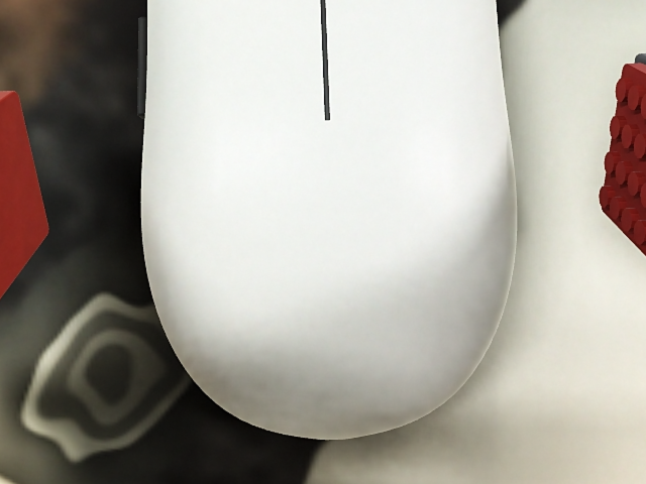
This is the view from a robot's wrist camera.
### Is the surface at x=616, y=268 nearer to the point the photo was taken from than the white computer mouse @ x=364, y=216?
no

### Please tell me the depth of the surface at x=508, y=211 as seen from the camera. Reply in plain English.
I'd say 97 mm.

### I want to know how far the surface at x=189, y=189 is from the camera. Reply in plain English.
Somewhere near 91 mm.

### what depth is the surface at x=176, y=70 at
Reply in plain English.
It's roughly 93 mm from the lens.

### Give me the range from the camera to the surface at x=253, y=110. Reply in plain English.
89 mm from the camera.

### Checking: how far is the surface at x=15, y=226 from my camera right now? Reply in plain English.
Its depth is about 90 mm.

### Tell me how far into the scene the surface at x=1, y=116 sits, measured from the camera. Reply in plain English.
Estimated at 88 mm.

